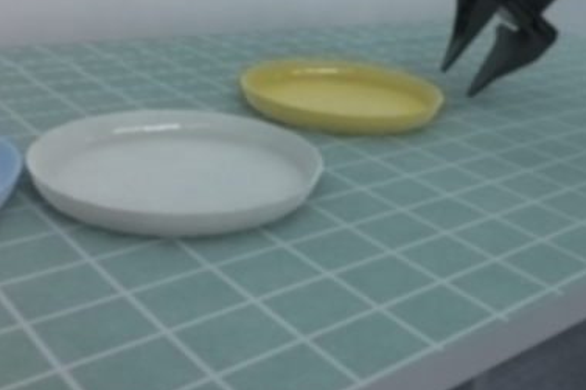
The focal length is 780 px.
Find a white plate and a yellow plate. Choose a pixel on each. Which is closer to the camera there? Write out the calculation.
White plate: at (84, 157), depth ~ 52.0 cm
Yellow plate: at (369, 95), depth ~ 74.3 cm
Depths: 52.0 < 74.3
Closer to the camera: white plate
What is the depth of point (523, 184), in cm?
57.2
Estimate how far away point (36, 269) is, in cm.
38.4
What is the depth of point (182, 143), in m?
0.565
